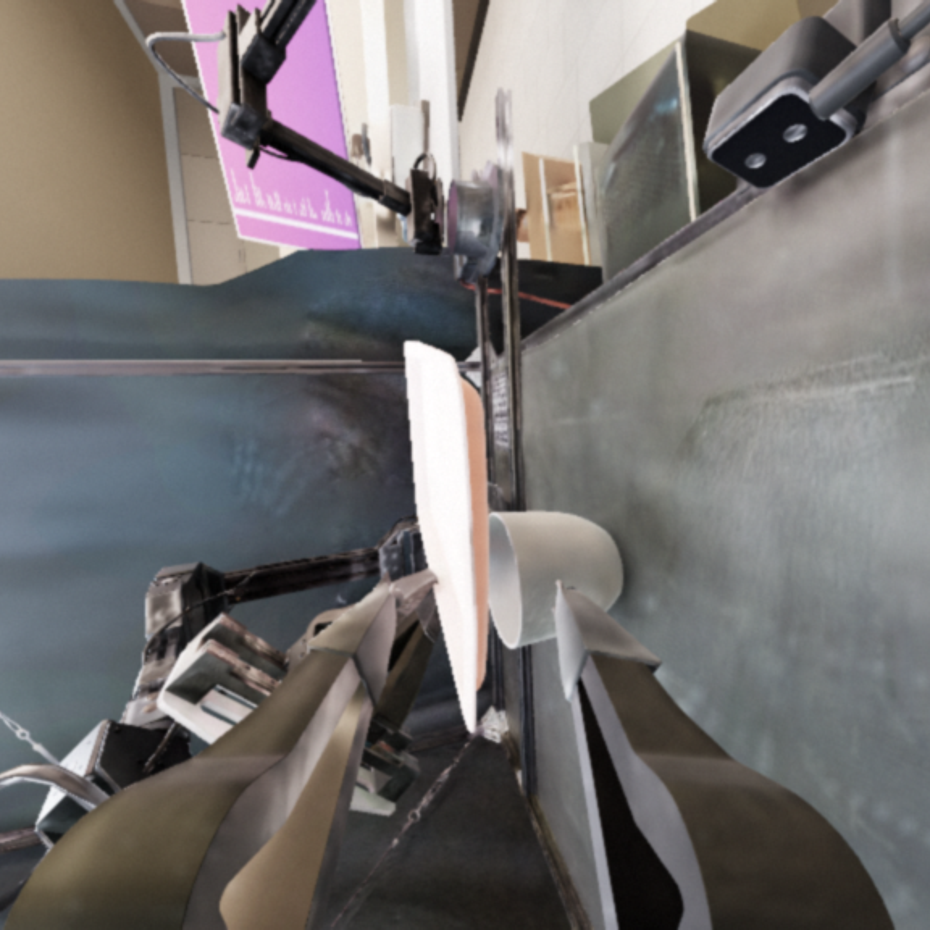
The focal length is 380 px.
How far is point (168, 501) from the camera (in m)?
0.70
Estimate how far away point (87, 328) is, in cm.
62.2
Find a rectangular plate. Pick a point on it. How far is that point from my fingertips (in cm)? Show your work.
Where the fingertips would meet: at (478, 600), depth ≈ 12.0 cm
Rectangular plate: at (465, 511), depth ≈ 10.9 cm
Forward = object depth − fingertip depth = 10.9 − 12.0 = -1.1 cm
Right of the fingertips ≈ -0.3 cm
Down from the fingertips ≈ -2.9 cm
Distance = √(forward² + right² + down²) = √((-1.1)² + (-0.3)² + (-2.9)²) = 3.1 cm
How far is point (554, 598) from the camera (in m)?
0.31
